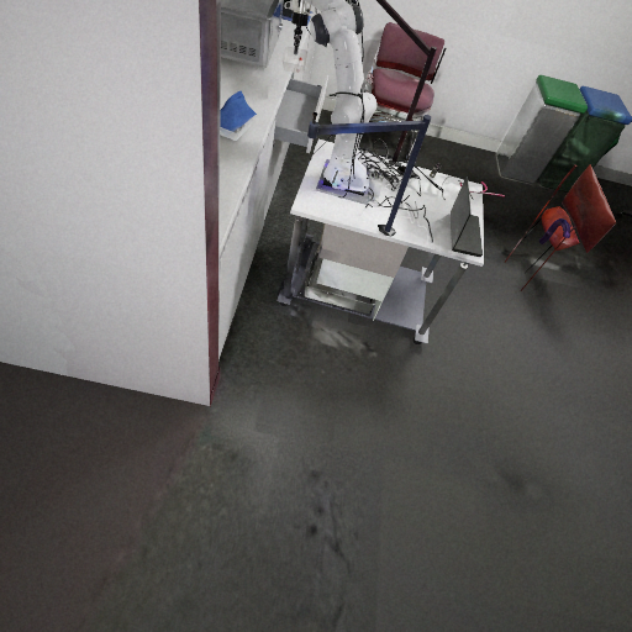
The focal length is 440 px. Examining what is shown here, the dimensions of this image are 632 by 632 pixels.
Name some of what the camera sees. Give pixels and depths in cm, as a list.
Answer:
- laptop [461, 227]: 192.7 cm
- blue cloth [231, 117]: 196.4 cm

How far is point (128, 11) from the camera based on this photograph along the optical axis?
843 mm

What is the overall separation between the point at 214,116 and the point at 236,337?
4.839ft

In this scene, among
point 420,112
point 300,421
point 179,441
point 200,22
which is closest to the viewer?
point 200,22

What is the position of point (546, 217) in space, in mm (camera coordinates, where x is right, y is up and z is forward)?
(1496, 638, 2885)

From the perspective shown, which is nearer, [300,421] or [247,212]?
[247,212]

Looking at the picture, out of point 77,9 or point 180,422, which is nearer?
point 77,9

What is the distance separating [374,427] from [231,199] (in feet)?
4.268

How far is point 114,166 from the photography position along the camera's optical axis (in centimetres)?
112.7

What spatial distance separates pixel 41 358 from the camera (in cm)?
201.7

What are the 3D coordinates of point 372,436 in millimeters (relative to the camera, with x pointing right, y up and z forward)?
(280, -600, 2212)

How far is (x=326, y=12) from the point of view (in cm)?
171.7

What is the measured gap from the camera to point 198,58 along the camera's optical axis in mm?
892

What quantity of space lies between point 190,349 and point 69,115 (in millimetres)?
957

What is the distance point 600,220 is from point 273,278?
183.6 centimetres

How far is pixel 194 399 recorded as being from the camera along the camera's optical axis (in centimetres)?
212.2

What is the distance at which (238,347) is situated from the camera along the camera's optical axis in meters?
2.382

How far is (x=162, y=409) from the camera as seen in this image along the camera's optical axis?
210.6 centimetres
